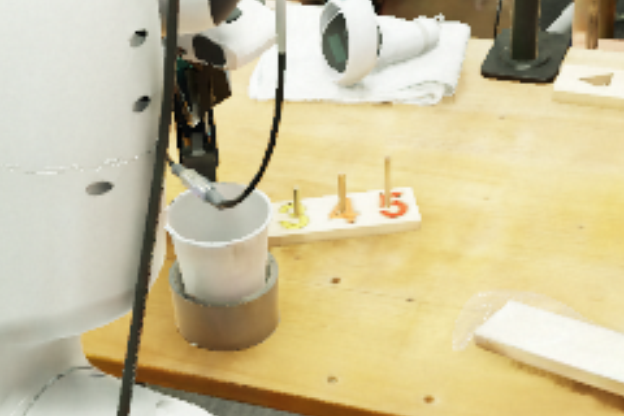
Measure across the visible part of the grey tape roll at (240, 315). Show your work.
True span ≈ 8.6 cm
Edge pixels: (174, 308), (277, 299)
Span in the image = sqrt((277 - 174)^2 + (308 - 299)^2) = 103 px
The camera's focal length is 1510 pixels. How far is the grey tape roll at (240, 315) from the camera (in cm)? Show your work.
Distance from the camera = focal length * true span / span in the image = 1510 * 8.6 / 103 = 126.1 cm
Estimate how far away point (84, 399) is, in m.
0.771
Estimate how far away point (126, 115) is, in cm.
67.4
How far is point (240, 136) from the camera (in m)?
1.511
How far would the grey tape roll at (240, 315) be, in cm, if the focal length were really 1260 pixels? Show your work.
Distance from the camera = focal length * true span / span in the image = 1260 * 8.6 / 103 = 105.2 cm
